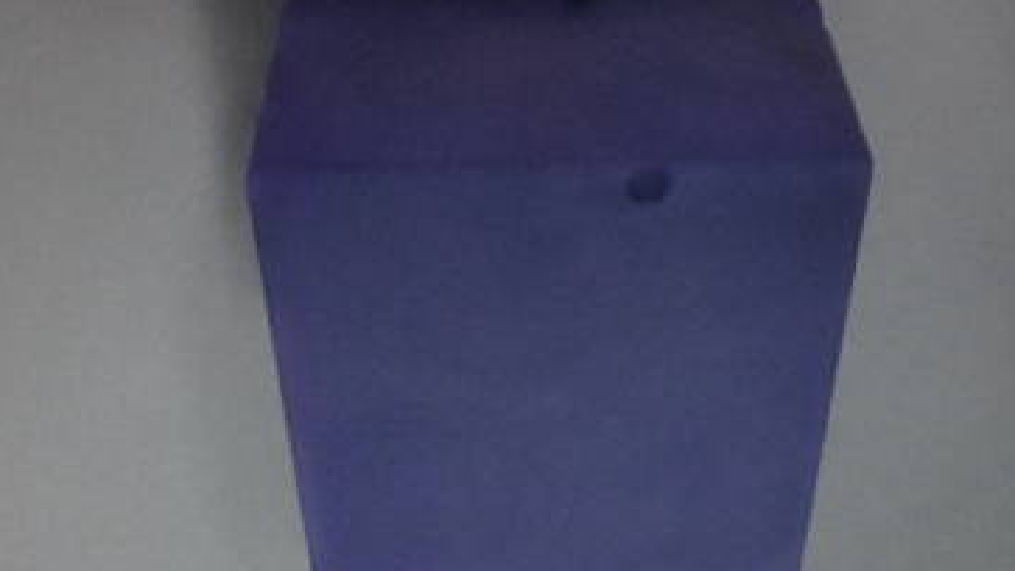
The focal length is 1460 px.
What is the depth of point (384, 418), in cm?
15.6
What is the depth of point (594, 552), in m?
0.171
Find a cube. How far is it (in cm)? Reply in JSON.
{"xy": [644, 312], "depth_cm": 14.6}
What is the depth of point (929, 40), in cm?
19.1
